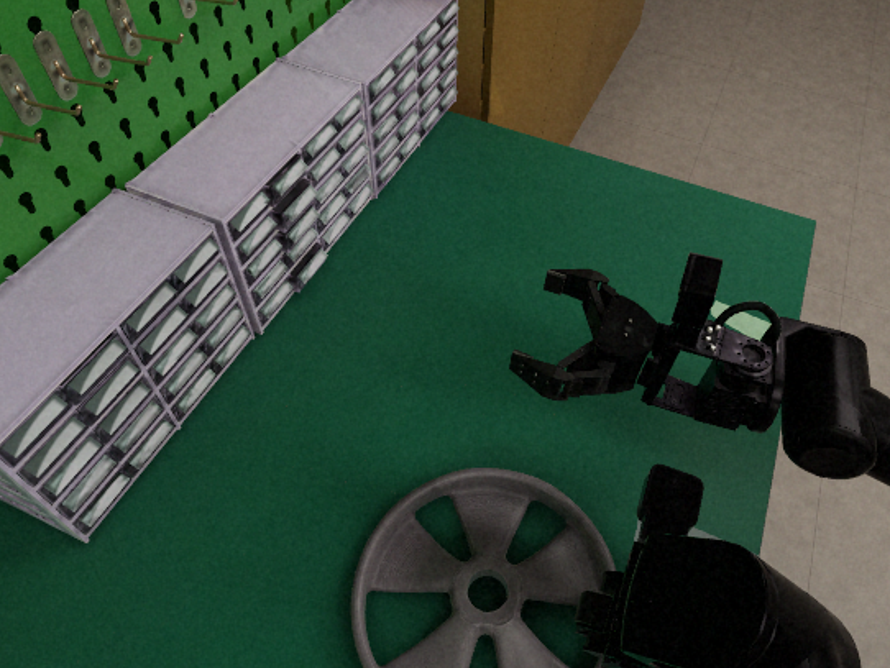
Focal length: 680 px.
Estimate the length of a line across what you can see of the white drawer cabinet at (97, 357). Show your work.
Physical size: about 25.6 cm
Edge pixels: (5, 281), (180, 425)
Size in pixels = sqrt((180 - 5)^2 + (425 - 281)^2) = 227 px
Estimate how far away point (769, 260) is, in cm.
112.9
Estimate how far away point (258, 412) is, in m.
0.901
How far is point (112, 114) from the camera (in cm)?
79.8
